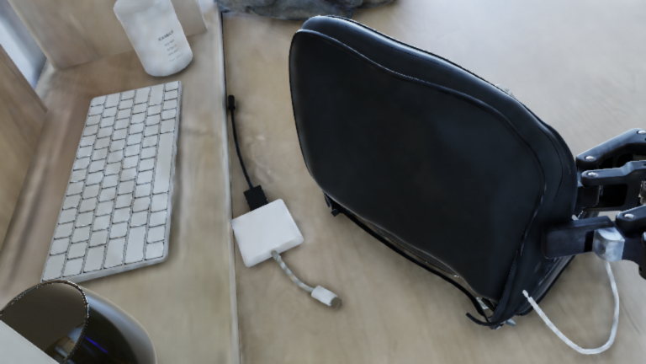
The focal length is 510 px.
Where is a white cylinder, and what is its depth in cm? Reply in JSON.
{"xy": [158, 45], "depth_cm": 63.3}
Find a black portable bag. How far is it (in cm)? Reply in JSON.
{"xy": [405, 107], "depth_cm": 31.7}
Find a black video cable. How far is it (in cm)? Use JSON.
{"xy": [260, 200], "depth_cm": 50.3}
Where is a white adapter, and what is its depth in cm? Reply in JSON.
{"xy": [273, 217], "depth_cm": 48.3}
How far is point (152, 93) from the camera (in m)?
0.63
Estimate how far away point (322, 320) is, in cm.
41.5
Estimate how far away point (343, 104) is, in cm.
36.1
